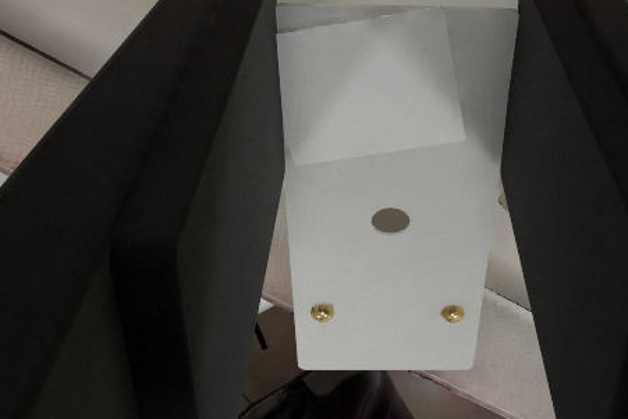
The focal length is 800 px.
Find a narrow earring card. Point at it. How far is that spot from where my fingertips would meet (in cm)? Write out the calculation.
Where the fingertips would meet: pixel (396, 76), depth ≈ 7.8 cm
Narrow earring card: pixel (364, 241), depth ≈ 9.1 cm
Ahead = object depth - fingertip depth = 9.1 - 7.8 = 1.3 cm
Right of the fingertips ≈ -0.4 cm
Down from the fingertips ≈ 1.8 cm
Straight-line distance = √(ahead² + right² + down²) = √(1.3² + (-0.4)² + 1.8²) = 2.3 cm
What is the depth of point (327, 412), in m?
0.614
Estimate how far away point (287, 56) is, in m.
0.075
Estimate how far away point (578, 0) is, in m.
0.066
